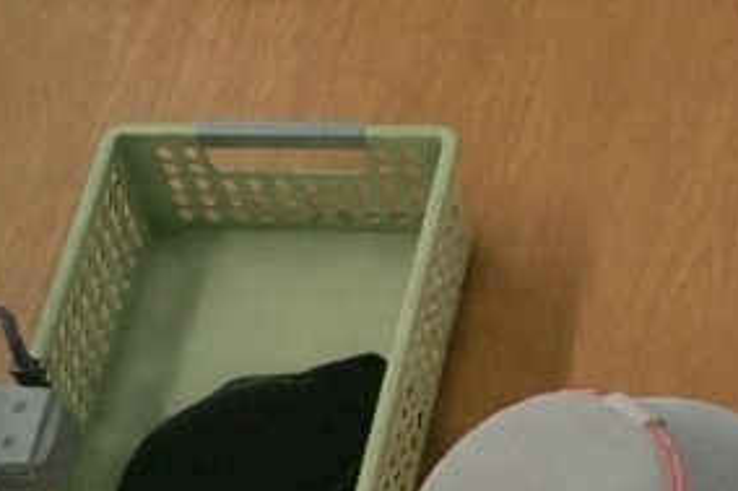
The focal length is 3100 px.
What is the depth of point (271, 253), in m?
1.769
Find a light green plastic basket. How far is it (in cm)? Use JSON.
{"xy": [292, 300], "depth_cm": 174.5}
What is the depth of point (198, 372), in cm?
172.3
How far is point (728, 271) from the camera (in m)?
1.714
